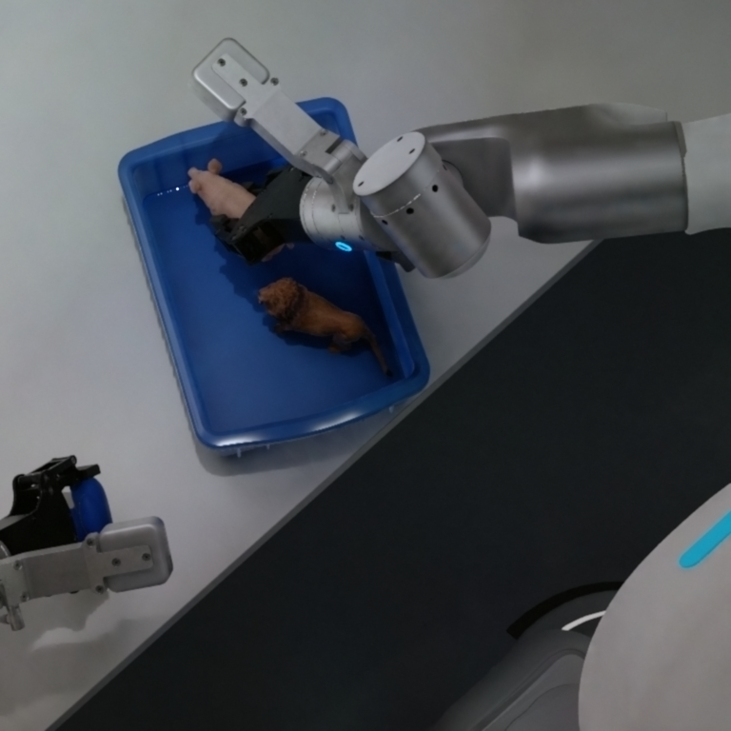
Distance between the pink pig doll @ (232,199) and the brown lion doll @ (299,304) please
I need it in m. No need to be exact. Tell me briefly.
About 0.1 m apart.
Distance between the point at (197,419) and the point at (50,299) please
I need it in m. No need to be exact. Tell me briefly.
About 0.2 m apart.
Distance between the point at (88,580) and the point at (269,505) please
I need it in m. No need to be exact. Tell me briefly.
About 0.3 m apart.
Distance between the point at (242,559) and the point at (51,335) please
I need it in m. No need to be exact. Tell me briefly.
About 0.2 m apart.
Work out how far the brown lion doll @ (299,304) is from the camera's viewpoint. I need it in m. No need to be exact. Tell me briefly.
About 1.8 m from the camera.
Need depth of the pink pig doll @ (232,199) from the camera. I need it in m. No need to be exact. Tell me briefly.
Close to 1.8 m.
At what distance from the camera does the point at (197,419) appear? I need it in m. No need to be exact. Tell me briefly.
Maybe 1.8 m.
